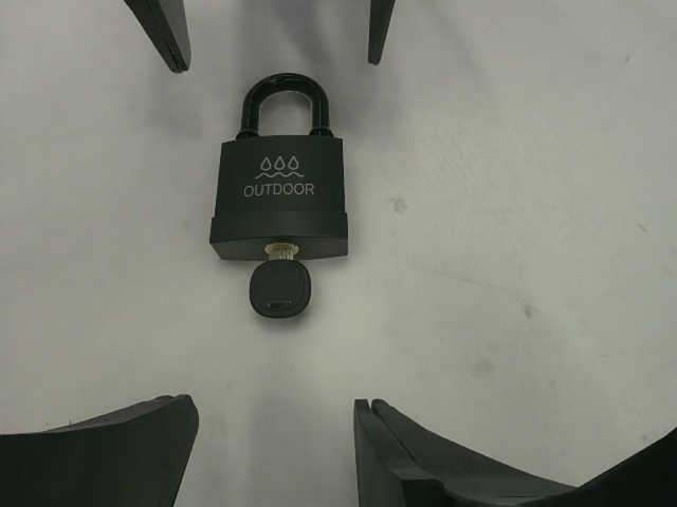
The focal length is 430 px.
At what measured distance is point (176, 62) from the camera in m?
0.172

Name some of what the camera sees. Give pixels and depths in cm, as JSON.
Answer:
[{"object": "black padlock", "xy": [303, 205], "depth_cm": 17.3}, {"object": "key", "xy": [286, 285], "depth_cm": 16.9}]

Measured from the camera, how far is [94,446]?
69 mm

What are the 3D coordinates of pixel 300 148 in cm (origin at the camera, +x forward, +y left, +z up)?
(18.4, 1.6, 4.5)

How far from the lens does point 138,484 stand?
0.275 feet

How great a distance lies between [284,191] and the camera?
17.5cm

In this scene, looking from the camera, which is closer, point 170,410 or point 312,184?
point 170,410

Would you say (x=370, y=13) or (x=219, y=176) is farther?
(x=219, y=176)

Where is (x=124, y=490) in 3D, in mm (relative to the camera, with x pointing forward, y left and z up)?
(79, 39, -44)

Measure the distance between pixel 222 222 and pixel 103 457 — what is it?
0.366 ft

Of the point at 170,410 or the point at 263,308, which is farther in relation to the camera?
the point at 263,308

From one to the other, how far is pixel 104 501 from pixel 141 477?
0.013 meters

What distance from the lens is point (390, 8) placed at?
0.153m

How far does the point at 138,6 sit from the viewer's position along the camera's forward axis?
15.1cm

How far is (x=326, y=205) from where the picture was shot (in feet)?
0.572

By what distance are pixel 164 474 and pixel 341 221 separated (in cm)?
10.6

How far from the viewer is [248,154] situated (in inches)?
7.26
